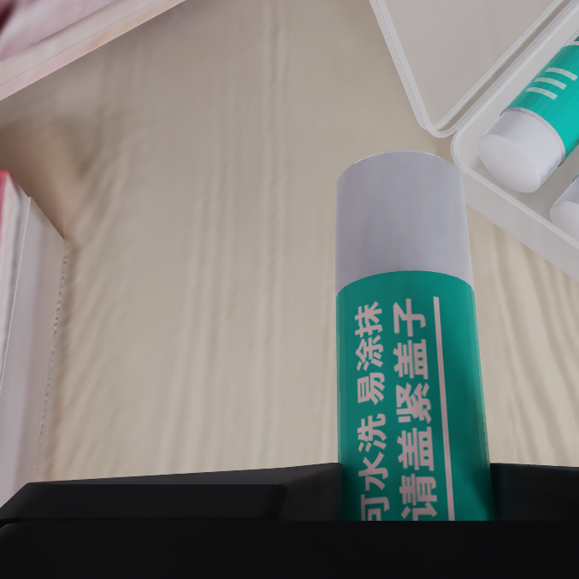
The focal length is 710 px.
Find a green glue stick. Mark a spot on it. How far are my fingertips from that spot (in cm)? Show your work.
Where the fingertips would meet: at (413, 501), depth ≈ 12.0 cm
Green glue stick: at (380, 233), depth ≈ 12.2 cm
Forward = object depth − fingertip depth = 12.2 − 12.0 = 0.2 cm
Right of the fingertips ≈ -0.5 cm
Down from the fingertips ≈ -4.5 cm
Distance = √(forward² + right² + down²) = √(0.2² + (-0.5)² + (-4.5)²) = 4.5 cm
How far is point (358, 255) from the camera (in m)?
0.123
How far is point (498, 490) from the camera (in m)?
0.108
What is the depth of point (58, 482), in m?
0.048
